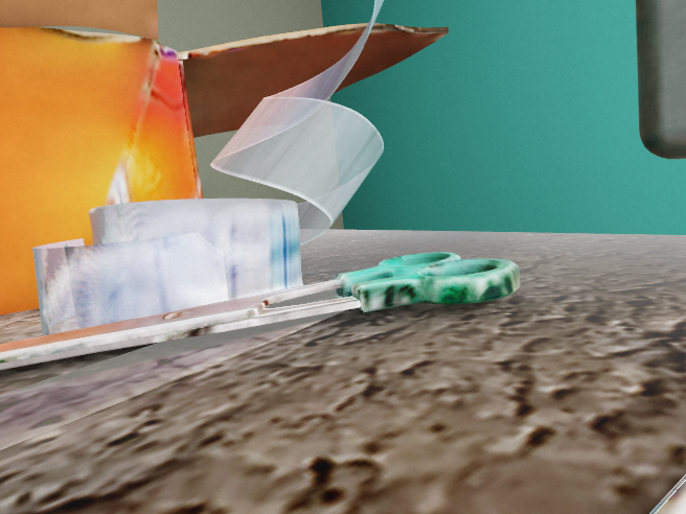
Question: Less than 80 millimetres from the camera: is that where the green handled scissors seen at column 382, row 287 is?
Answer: no

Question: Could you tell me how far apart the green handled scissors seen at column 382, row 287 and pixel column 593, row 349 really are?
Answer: 49 millimetres

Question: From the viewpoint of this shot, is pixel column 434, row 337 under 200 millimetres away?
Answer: yes

